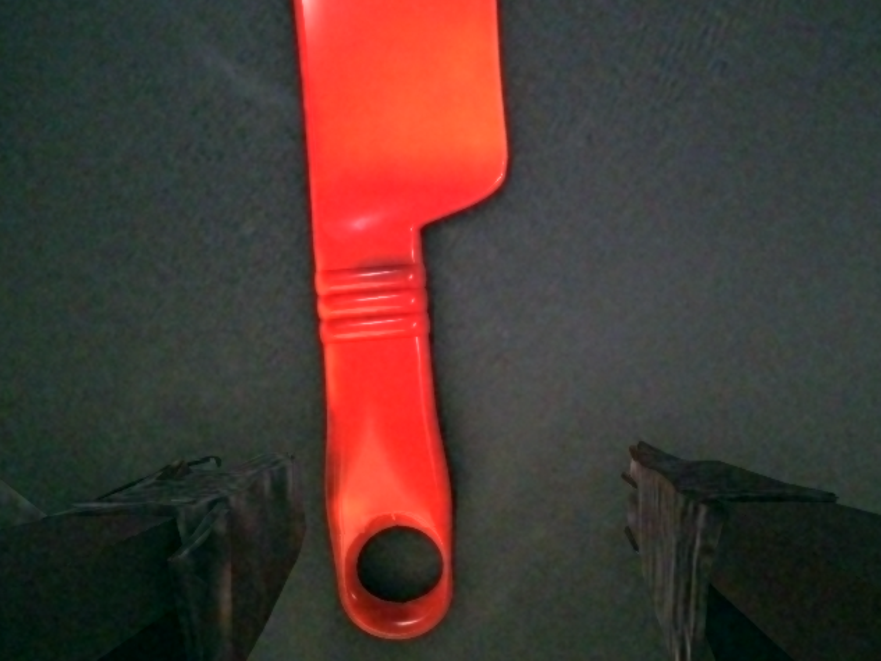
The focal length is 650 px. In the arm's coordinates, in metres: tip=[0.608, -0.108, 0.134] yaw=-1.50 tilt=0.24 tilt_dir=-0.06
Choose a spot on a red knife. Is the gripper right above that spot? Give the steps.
Red knife: pixel (395, 123)
Where the gripper would land: (469, 406)
Gap right in the image ≈ -0.014 m
Gap up in the image ≈ 0.058 m
Image right, in the arm's axes = (cos(yaw), sin(yaw)) = (cos(-1.50), sin(-1.50)) = (0.071, -0.997)
Image up, in the arm's axes = (-sin(yaw), cos(yaw)) = (0.997, 0.071)
Move = gap right × image right + gap up × image up = -0.014 × (0.071, -0.997) + 0.058 × (0.997, 0.071) = (0.057, 0.018) m
New position = tip + move = (0.608, -0.108) + (0.057, 0.018) = (0.665, -0.090) m
Length of the move = √(0.057² + 0.018²) = 0.060 m
Lined up (within 0.02 m)? 0.060 ≥ 0.02, so no
